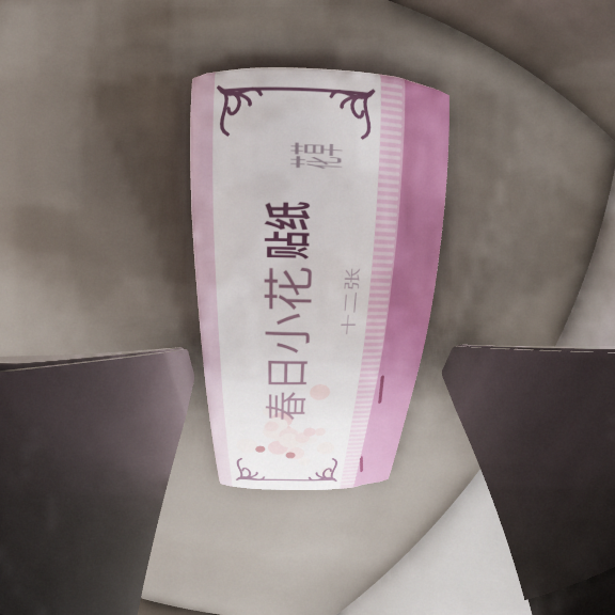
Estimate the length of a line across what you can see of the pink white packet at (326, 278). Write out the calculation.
True size ≈ 6.3 cm
Edges: (196, 278), (435, 278)
Apparent size = 435 − 196 = 239 px
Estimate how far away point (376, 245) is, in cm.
8.1
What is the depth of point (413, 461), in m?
0.119
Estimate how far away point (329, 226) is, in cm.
8.0
